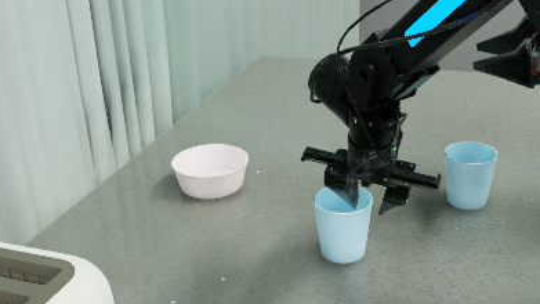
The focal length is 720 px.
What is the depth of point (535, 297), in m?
0.90
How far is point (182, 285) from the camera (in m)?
0.93
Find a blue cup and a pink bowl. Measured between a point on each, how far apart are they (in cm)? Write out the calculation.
Blue cup: at (460, 169), depth ≈ 106.3 cm
Pink bowl: at (220, 178), depth ≈ 111.5 cm
Offset across the image ≈ 36.2 cm
Depth offset = 111.5 - 106.3 = 5.2 cm
Straight-line distance = √(offset across the image² + depth offset²) = √(36.2² + 5.2²) = 36.6 cm
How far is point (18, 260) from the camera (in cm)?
68.1
